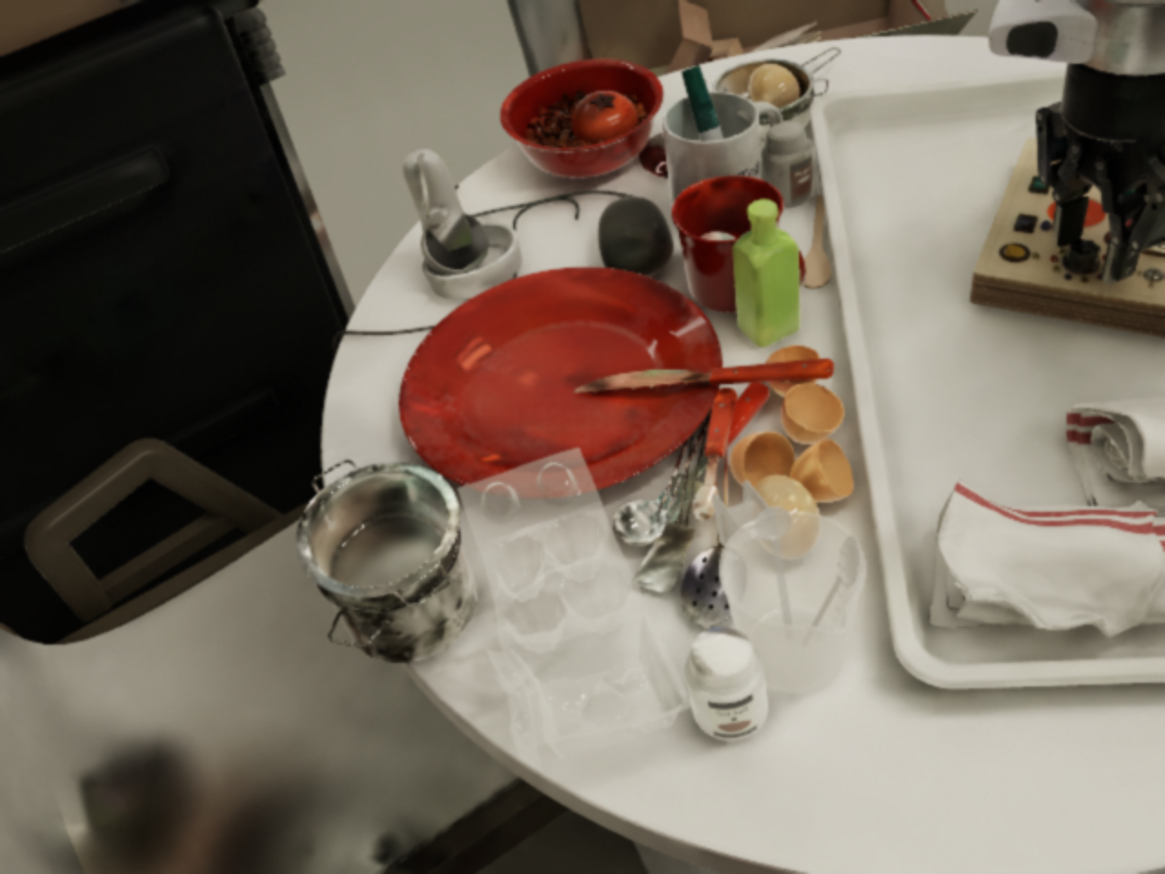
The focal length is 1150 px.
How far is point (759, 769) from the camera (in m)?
0.68
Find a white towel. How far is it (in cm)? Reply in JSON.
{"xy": [1120, 554], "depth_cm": 66.4}
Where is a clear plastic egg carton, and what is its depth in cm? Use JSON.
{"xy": [623, 676], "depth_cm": 71.7}
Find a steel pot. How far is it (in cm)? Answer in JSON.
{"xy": [421, 640], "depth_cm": 75.4}
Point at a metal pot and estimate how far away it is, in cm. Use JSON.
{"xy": [403, 519], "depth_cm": 78.9}
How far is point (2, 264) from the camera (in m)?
1.14
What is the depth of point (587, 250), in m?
1.05
